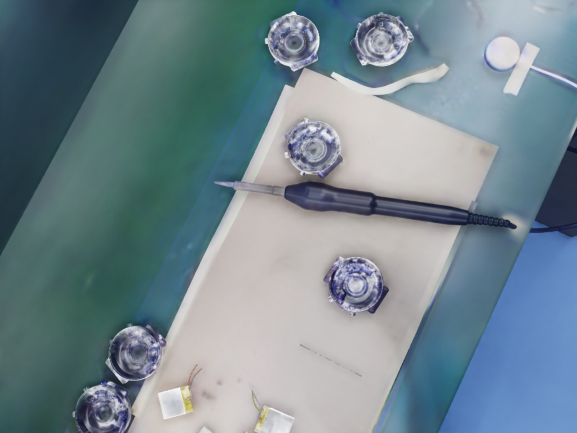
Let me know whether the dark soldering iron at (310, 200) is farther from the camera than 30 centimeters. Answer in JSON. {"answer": true}
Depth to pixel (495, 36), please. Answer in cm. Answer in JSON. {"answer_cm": 59.6}
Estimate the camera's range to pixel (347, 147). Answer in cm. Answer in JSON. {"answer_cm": 59.0}
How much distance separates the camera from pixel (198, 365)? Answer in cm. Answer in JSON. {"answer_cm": 57.3}
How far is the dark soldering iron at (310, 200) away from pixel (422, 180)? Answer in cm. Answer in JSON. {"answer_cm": 9.9}
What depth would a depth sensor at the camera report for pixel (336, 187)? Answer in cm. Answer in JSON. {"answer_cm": 56.8}
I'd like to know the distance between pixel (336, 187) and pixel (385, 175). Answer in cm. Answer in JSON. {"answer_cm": 4.7}
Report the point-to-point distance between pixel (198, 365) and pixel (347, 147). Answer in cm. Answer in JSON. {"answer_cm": 22.1}
